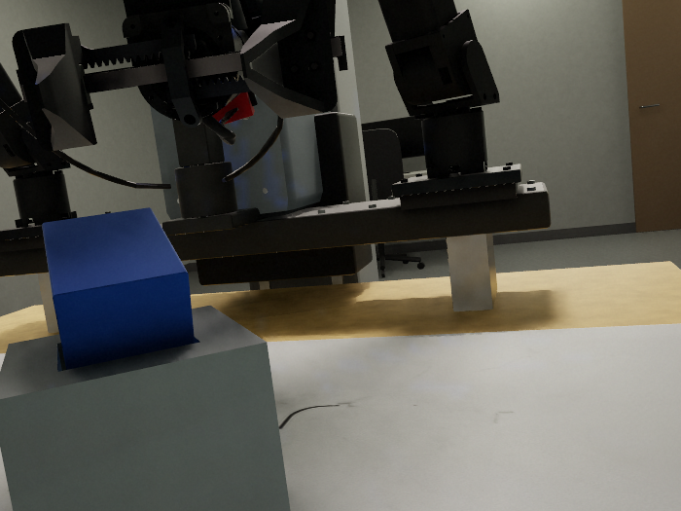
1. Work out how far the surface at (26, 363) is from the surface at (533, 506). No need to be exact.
Approx. 8 in
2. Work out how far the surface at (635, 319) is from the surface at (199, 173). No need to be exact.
Approx. 17 in
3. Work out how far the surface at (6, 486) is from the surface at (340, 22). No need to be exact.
Approx. 31 in
